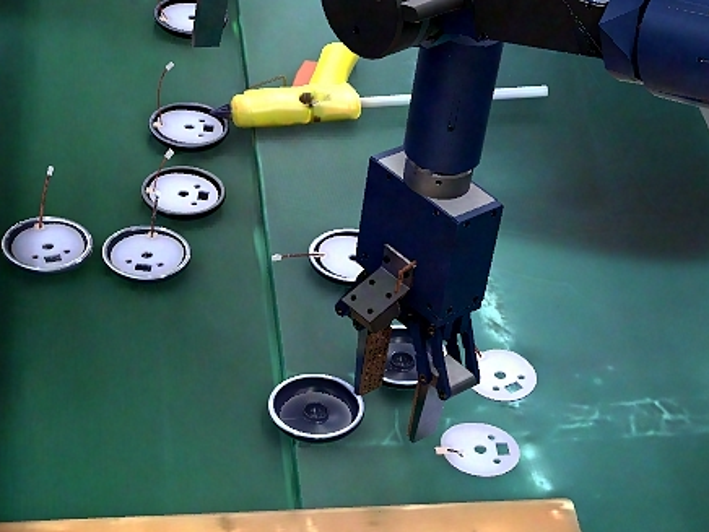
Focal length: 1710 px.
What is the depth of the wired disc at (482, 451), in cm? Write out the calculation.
True size ≈ 5.6 cm
Edge pixels: (444, 432), (513, 467)
Apparent size = sqrt((513 - 444)^2 + (467 - 432)^2) = 77 px
Distance = focal length * true size / apparent size = 1710 * 5.6 / 77 = 124.4 cm
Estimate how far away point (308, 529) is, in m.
1.117
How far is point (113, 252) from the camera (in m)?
1.311
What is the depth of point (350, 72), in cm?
151.3
